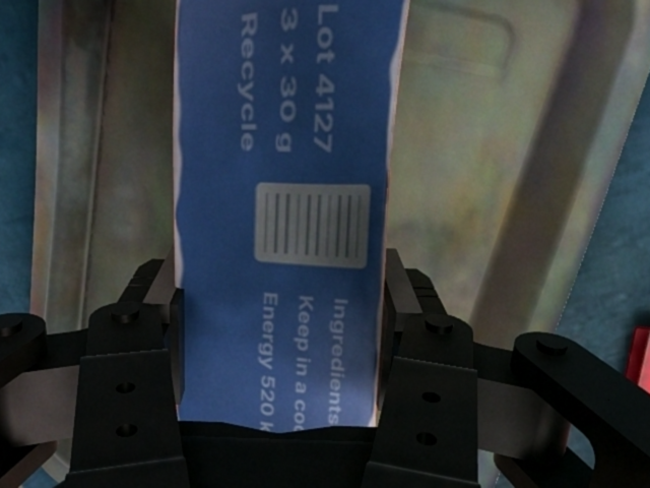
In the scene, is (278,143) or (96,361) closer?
(96,361)

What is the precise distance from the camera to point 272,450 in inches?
3.26

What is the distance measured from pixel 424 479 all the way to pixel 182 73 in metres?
0.081

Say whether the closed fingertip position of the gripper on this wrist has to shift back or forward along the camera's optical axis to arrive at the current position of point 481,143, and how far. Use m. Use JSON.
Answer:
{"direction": "forward", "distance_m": 0.070}

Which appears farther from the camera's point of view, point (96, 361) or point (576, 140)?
point (576, 140)

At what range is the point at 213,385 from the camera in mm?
131

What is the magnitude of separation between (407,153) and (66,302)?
0.468ft

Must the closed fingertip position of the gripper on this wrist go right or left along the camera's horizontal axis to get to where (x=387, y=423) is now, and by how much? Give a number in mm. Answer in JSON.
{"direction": "right", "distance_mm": 17}

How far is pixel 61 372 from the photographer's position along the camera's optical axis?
0.105 metres

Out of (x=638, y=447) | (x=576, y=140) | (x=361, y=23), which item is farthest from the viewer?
(x=576, y=140)

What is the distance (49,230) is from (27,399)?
0.141 metres

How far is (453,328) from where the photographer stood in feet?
0.378

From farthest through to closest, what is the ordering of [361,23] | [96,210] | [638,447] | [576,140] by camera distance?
[96,210] → [576,140] → [361,23] → [638,447]

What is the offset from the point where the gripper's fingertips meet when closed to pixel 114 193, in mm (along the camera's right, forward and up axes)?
(-69, 85, 30)

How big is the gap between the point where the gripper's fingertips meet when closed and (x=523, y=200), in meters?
0.111

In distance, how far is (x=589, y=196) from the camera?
0.214m

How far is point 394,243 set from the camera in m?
0.239

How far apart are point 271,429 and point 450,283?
127mm

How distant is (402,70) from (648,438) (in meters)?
0.155

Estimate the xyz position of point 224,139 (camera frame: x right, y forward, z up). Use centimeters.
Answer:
(-1.8, 11.8, 1.9)

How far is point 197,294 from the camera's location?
0.414ft

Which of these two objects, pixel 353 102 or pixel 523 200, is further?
pixel 523 200

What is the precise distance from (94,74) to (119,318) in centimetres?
14.1

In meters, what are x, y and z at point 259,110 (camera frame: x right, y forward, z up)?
(-0.012, 0.116, 0.024)

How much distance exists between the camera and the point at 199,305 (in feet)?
0.416

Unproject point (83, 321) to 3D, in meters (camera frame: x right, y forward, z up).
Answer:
(-0.098, 0.260, -0.031)

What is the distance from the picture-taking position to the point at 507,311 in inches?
9.35
